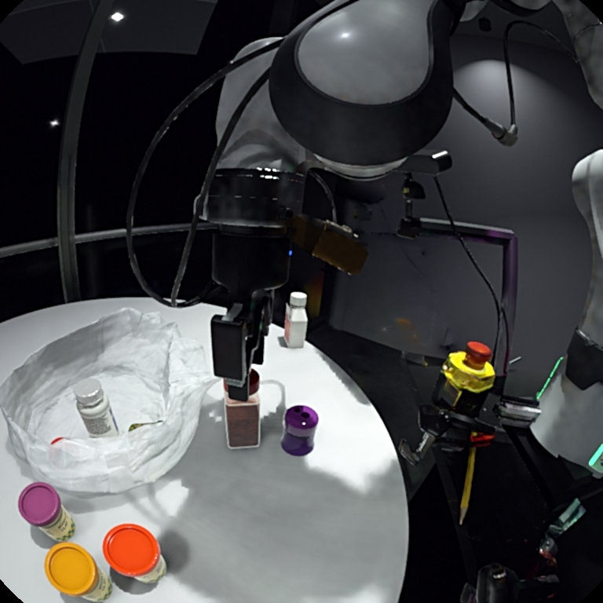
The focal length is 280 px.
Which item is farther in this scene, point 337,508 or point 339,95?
point 337,508

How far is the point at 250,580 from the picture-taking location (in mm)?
166

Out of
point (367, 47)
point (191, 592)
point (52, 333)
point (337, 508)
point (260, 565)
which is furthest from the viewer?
point (52, 333)

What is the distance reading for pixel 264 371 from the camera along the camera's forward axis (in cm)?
51.1

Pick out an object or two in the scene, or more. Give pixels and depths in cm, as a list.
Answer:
- purple container [301, 447]: 32.7 cm
- spice jar [237, 433]: 32.0 cm
- stop button [465, 392]: 32.5 cm

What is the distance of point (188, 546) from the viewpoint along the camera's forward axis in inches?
7.39

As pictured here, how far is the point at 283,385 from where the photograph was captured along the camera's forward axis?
478mm

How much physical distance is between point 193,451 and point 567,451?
47.1cm

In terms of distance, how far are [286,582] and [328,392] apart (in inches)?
12.73

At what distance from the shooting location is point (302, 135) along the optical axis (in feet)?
0.420

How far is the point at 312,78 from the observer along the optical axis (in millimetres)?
100

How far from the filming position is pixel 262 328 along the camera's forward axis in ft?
1.059

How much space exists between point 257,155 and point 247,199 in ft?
0.116

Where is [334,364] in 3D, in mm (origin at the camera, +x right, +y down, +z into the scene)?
(66, 128, 560)

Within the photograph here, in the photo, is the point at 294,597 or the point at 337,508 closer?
the point at 294,597

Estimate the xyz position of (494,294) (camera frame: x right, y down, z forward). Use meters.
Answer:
(0.338, -0.012, 0.416)

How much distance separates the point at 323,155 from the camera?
0.134 metres

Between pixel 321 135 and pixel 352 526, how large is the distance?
0.347 metres
